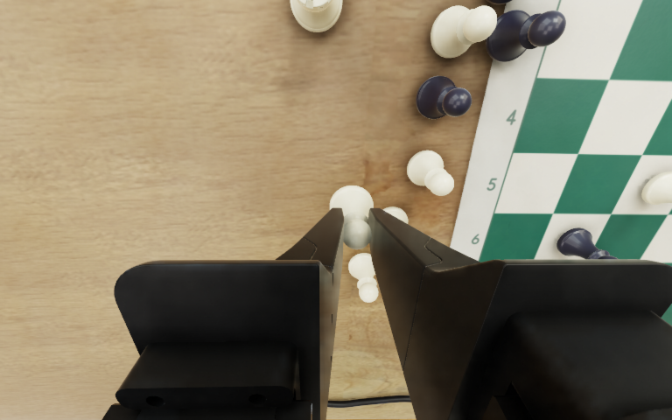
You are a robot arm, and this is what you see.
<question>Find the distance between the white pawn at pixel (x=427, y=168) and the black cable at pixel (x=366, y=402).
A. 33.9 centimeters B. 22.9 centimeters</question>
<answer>B</answer>
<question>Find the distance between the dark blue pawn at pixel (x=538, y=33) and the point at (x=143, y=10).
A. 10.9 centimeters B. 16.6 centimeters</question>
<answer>B</answer>
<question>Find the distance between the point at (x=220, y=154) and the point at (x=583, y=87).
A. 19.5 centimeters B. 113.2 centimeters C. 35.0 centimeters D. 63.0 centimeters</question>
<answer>A</answer>
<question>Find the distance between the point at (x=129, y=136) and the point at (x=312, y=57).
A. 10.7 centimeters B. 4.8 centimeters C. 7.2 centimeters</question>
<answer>A</answer>
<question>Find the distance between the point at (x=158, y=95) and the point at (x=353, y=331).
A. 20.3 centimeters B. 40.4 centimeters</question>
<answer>A</answer>
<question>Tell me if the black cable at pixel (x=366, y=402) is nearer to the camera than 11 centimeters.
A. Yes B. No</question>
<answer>B</answer>
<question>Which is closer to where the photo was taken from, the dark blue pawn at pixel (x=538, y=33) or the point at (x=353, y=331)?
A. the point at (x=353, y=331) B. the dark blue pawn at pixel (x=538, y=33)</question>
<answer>B</answer>
